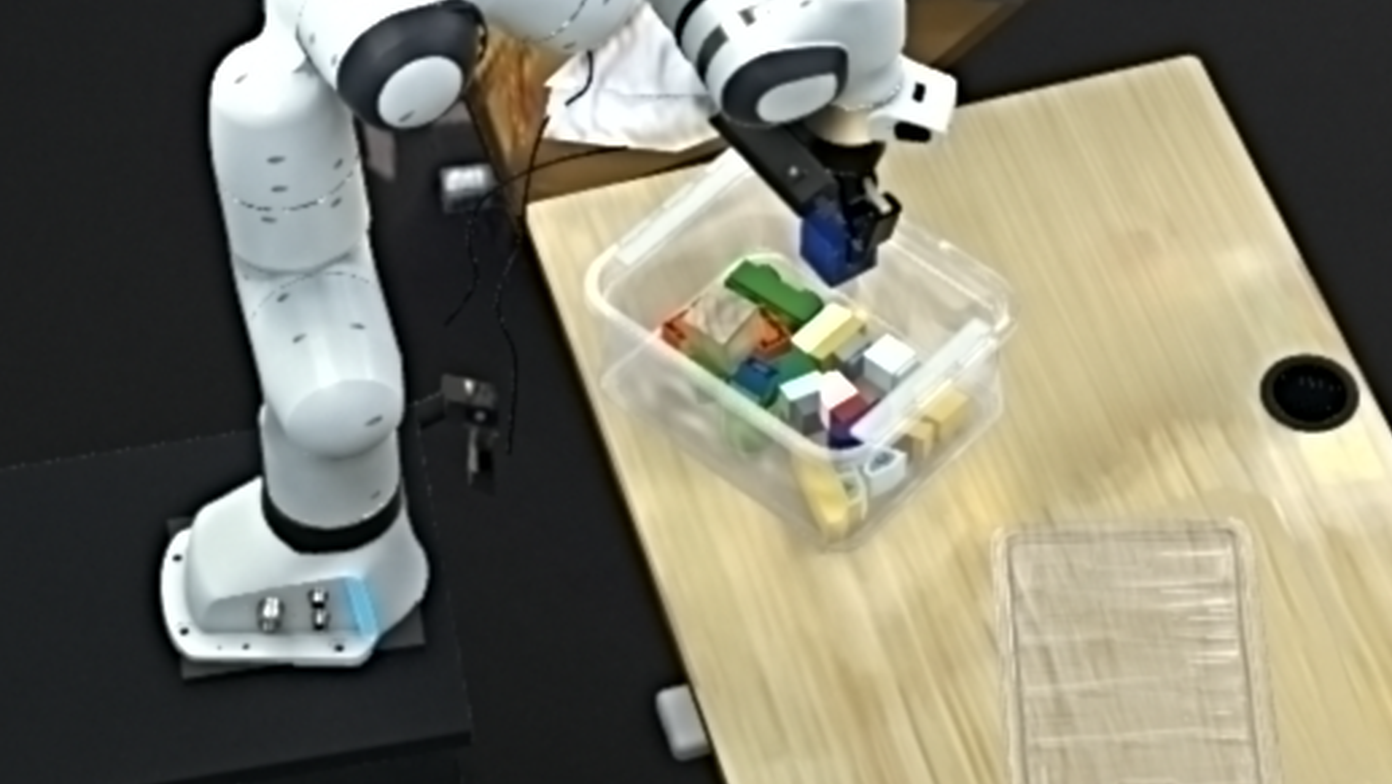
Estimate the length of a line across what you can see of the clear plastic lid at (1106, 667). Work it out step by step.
Actual size ~ 23.3 cm
Edges: (999, 675), (1267, 656)
Size in pixels = sqrt((1267 - 999)**2 + (675 - 656)**2) = 269 px
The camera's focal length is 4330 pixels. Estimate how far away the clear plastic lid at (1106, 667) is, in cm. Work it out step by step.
Distance = focal length * actual size / size in pixels = 4330 * 23.3 / 269 = 375.1 cm
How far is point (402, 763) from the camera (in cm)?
446.5
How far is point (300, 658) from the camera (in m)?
3.656
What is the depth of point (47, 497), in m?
3.786
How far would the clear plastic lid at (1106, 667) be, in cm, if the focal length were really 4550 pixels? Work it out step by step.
Distance = focal length * actual size / size in pixels = 4550 * 23.3 / 269 = 394.1 cm
